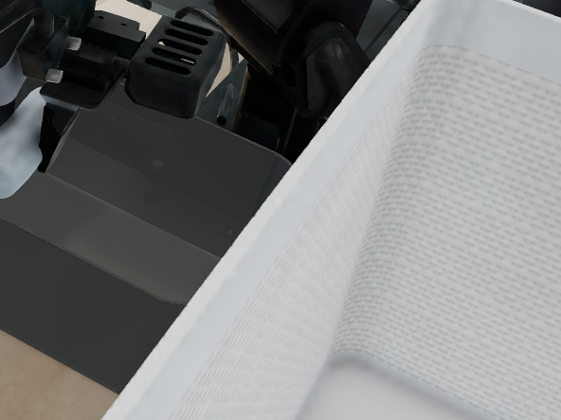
Estimate the camera's range to the white bandage roll seen at x=10, y=164. (Unit: millimetres) Number only. -> 458
Given the point at x=526, y=118 and the point at x=377, y=294, return the one closer to the camera. -> point at x=526, y=118
Estimate the camera's range to the point at x=195, y=102. (Unit: millimetres) Number only. -> 424
